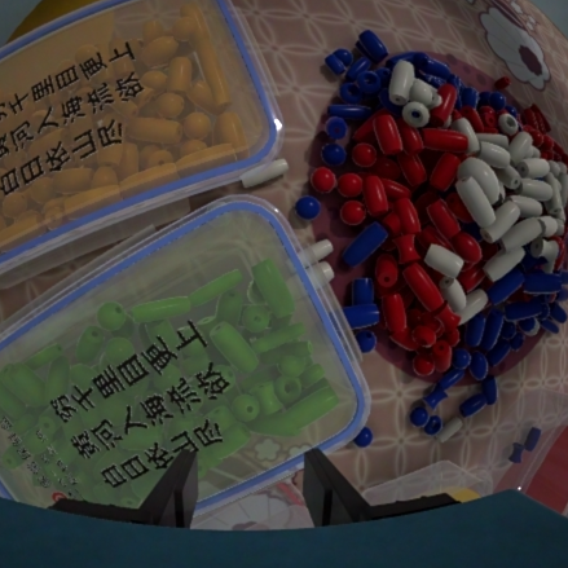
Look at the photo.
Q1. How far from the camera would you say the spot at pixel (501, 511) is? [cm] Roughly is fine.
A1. Approximately 6 centimeters.

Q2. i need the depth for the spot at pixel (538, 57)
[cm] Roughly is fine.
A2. It's about 28 centimeters away.

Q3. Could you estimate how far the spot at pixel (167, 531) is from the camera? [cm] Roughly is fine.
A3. Roughly 5 centimeters from the viewpoint.

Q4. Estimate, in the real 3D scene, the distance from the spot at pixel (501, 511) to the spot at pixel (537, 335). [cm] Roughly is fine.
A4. 29 centimeters

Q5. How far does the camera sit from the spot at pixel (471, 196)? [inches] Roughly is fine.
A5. The camera is 7 inches from the spot at pixel (471, 196).

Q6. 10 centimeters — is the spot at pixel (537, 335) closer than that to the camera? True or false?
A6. false

